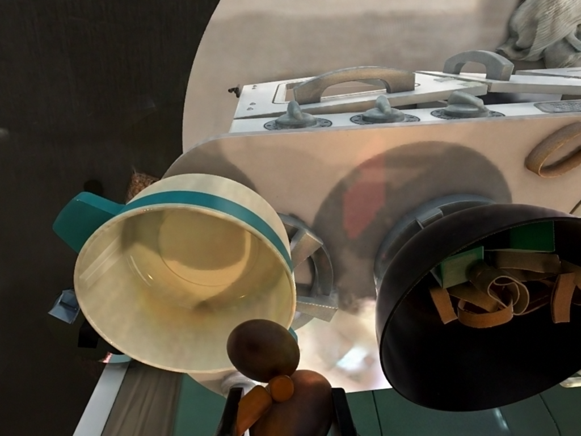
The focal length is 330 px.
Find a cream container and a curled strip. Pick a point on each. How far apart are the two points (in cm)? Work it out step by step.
Cream container: at (197, 280), depth ≈ 25.4 cm
Curled strip: at (489, 322), depth ≈ 23.9 cm
Difference across the image ≈ 21.9 cm
Depth difference = 25.4 - 23.9 = 1.5 cm
Distance = √(difference across the image² + depth difference²) = √(21.9² + 1.5²) = 22.0 cm
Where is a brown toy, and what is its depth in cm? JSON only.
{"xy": [265, 360], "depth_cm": 14.4}
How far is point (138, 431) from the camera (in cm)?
130.9
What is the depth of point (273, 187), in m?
0.254
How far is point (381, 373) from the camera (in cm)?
36.9
